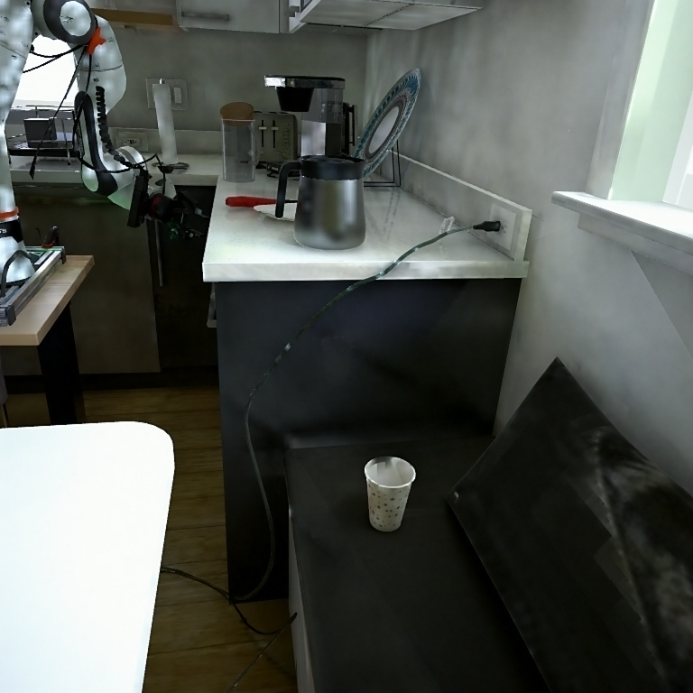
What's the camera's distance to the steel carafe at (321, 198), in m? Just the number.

1.12

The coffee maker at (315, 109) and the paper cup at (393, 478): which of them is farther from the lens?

coffee maker

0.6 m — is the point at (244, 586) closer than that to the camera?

No.

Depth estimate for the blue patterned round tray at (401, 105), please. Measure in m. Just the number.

1.83

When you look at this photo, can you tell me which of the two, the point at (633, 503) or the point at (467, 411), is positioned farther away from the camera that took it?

point at (467, 411)

